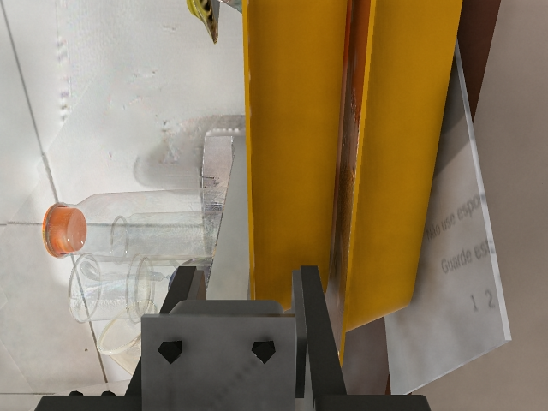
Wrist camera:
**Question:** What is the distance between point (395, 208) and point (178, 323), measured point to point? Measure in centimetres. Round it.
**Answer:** Approximately 11 centimetres

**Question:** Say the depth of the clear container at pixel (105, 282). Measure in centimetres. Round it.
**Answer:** Approximately 42 centimetres

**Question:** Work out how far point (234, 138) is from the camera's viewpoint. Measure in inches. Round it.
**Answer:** Approximately 24 inches

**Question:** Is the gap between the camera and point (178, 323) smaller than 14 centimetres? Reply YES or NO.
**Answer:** YES

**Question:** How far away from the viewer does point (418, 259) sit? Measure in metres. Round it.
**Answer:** Approximately 0.18 metres

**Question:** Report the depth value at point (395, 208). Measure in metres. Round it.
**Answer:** Approximately 0.17 metres

